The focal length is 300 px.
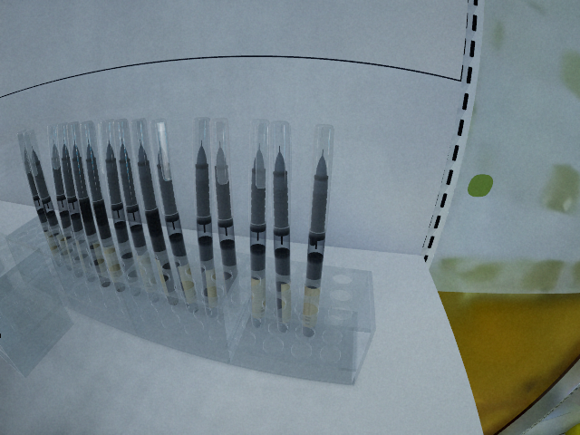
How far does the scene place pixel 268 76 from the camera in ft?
0.773

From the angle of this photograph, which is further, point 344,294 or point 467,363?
point 467,363

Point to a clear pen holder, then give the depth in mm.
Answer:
(138, 309), 179 mm

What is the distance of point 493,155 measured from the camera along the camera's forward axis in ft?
1.063

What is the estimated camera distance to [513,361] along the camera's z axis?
1.706 ft

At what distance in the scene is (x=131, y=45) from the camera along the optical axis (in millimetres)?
230

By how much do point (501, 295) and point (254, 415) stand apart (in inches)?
19.61

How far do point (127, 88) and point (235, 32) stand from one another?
12.7cm

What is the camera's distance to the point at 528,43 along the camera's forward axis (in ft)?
0.798

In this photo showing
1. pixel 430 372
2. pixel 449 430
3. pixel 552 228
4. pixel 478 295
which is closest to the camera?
pixel 449 430

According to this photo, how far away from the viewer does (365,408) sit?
0.146 meters

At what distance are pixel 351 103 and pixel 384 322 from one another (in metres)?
0.182

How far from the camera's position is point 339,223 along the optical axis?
0.970ft

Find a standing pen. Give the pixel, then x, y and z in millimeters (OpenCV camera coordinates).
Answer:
[316,193], at (14, -12, 153)

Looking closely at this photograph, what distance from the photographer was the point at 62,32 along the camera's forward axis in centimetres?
22.2

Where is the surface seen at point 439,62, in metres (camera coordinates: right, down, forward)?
(0.127, -0.132, 0.207)

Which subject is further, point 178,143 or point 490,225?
point 490,225

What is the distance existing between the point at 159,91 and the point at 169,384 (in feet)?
0.827

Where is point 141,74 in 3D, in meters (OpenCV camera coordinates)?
(-0.146, -0.141, 0.244)
